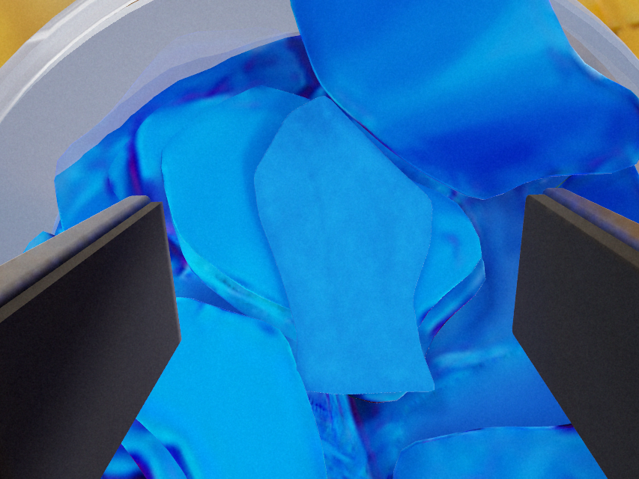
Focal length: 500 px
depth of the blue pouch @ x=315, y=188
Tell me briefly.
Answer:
It's roughly 169 millimetres from the lens.
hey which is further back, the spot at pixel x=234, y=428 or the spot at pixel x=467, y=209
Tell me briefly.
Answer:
That's the spot at pixel x=467, y=209.
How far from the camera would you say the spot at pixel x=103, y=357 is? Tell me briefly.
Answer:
67 millimetres or so.
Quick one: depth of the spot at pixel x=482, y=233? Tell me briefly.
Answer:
Approximately 186 millimetres.
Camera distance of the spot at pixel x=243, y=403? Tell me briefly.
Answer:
About 163 millimetres from the camera.
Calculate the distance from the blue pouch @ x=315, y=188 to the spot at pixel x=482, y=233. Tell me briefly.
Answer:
roughly 67 millimetres
